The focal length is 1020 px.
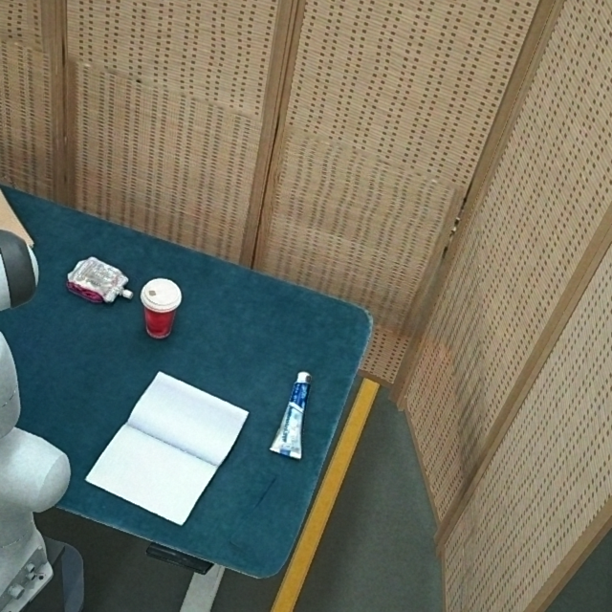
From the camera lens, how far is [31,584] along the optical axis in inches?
69.20

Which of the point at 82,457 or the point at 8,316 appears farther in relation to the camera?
the point at 8,316

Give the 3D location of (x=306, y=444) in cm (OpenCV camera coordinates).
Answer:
(0.1, 27.9, 205.8)

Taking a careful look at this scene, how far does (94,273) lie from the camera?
221.8cm

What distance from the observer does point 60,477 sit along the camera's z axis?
1.507m

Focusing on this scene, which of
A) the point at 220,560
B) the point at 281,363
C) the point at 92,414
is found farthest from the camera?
the point at 281,363

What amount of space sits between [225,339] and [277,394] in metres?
0.175

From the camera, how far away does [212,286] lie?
90.08 inches

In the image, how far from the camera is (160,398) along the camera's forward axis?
6.738 feet

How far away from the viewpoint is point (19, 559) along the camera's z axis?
1.696 metres

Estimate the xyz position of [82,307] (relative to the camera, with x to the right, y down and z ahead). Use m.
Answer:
(-0.481, 0.003, 2.193)

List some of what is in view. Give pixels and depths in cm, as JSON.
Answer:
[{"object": "white lid", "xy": [162, 289], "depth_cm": 210.3}, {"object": "open white notebook", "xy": [195, 423], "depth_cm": 202.5}]

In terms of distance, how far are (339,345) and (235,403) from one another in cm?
28.3

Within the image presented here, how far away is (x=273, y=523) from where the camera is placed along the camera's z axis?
193.2 cm

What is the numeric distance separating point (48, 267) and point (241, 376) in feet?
1.656

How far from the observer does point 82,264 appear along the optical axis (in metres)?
2.233

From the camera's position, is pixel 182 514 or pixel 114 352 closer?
pixel 182 514

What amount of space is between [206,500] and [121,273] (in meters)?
0.579
